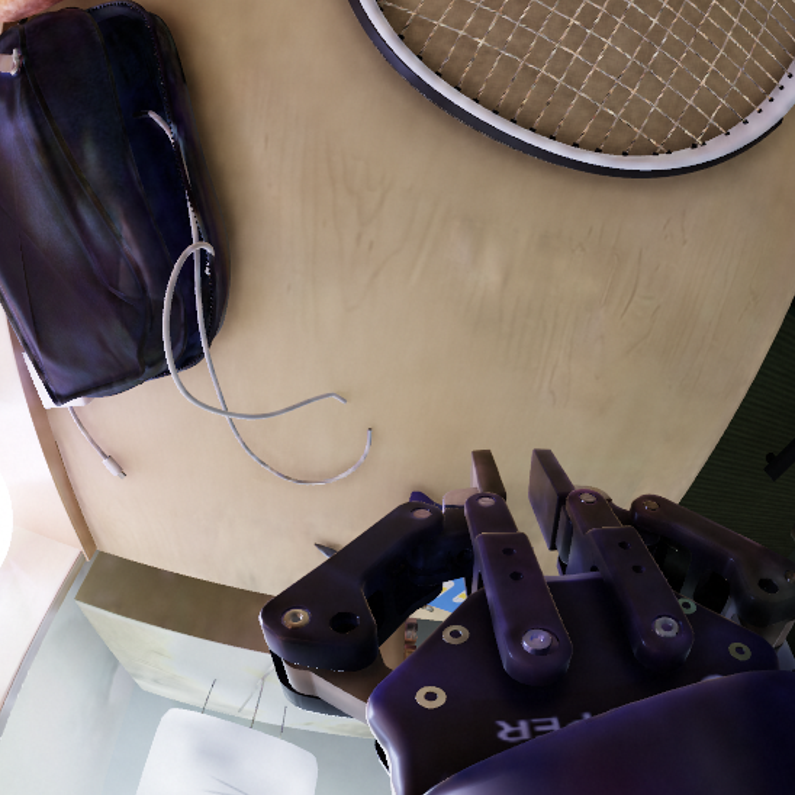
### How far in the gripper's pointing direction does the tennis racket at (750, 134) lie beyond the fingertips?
5.3 centimetres.

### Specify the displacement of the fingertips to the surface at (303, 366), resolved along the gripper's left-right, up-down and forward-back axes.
Left: 10.8 centimetres, up: 1.4 centimetres, forward: 12.0 centimetres.

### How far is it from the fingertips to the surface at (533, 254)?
13.3 centimetres.

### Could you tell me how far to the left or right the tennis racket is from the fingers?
Right: 14.1 centimetres.

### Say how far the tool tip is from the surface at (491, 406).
12.7 centimetres.

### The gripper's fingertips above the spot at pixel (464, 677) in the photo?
Yes.

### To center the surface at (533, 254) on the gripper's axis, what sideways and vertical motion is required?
Right: 2.8 centimetres, up: 8.3 centimetres.

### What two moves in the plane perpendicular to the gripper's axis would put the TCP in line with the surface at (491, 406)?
Right: 1.1 centimetres, down: 1.5 centimetres.

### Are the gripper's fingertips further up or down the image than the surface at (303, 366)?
Down.

